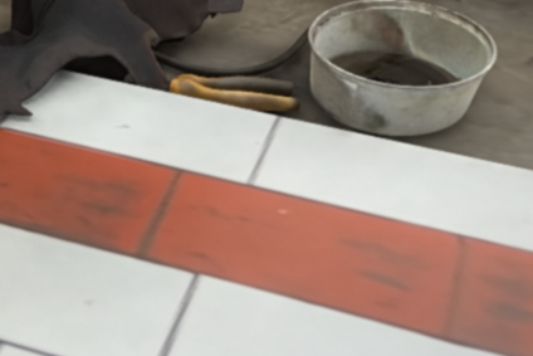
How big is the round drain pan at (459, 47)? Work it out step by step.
Real span: about 14.8 cm
Edges: (310, 67), (491, 67)
Span in pixels = 491 - 310 = 181 px
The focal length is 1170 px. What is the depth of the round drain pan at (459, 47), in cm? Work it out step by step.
Distance from the camera = focal length * real span / span in pixels = 1170 * 14.8 / 181 = 95.7 cm
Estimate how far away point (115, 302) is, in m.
0.776
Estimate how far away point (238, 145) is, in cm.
91.4
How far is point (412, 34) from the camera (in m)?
1.066
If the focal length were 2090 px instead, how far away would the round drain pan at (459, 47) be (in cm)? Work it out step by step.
Distance from the camera = focal length * real span / span in pixels = 2090 * 14.8 / 181 = 170.9 cm
